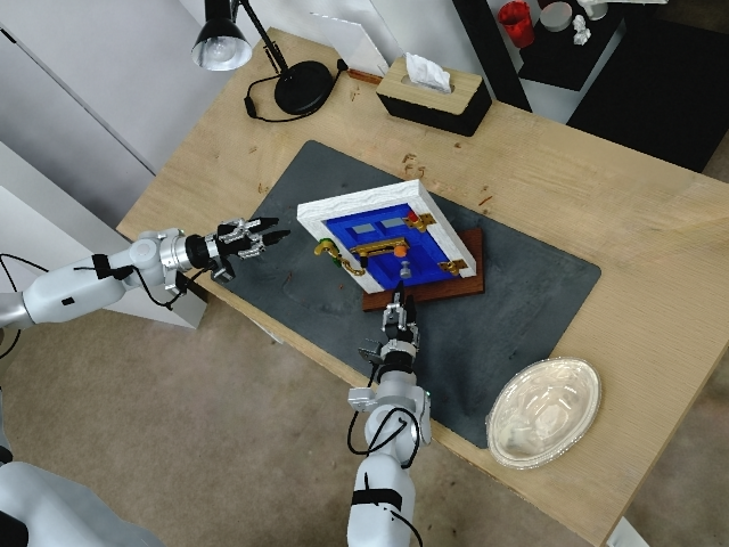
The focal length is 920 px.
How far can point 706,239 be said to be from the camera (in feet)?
5.410

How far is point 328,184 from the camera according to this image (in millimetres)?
2074

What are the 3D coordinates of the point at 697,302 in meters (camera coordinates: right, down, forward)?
(0.579, 0.051, 1.605)

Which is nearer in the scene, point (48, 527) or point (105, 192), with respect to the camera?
point (48, 527)

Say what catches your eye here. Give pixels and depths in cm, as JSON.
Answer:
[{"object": "sign stand", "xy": [340, 30], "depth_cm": 200.2}, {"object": "tissue box", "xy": [410, 109], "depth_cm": 200.5}, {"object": "track", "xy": [374, 250], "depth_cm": 169.6}]

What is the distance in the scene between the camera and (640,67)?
104.96 inches

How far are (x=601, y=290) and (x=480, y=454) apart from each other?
0.373 metres

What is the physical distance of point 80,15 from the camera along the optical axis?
2.436m

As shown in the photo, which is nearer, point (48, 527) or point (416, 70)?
point (48, 527)

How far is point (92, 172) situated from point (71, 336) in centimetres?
72.6

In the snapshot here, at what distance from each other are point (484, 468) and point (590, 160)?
2.114ft

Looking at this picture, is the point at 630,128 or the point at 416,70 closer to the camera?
the point at 416,70

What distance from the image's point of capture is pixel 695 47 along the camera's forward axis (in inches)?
103.09

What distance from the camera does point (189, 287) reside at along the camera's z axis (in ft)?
10.228

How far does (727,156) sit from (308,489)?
1.475 meters

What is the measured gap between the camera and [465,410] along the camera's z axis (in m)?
1.692

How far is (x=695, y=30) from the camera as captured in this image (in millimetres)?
2644

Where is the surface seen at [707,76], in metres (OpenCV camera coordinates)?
(0.952, -0.544, 2.558)
